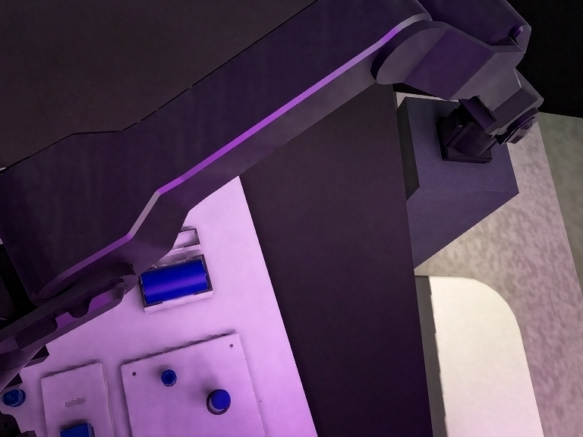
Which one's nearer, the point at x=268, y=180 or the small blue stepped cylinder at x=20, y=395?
The small blue stepped cylinder at x=20, y=395
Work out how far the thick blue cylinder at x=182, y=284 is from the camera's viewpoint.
~17.3 inches
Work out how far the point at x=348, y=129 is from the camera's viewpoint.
~23.5 inches
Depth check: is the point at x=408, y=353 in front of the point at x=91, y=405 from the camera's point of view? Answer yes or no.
No
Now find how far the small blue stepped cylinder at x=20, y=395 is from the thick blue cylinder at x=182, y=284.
~6.3 inches
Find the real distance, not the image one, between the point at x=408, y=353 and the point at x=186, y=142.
~14.6 inches
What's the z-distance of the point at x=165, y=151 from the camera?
~8.5 inches
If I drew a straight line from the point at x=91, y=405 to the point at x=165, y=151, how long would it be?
~11.6 inches
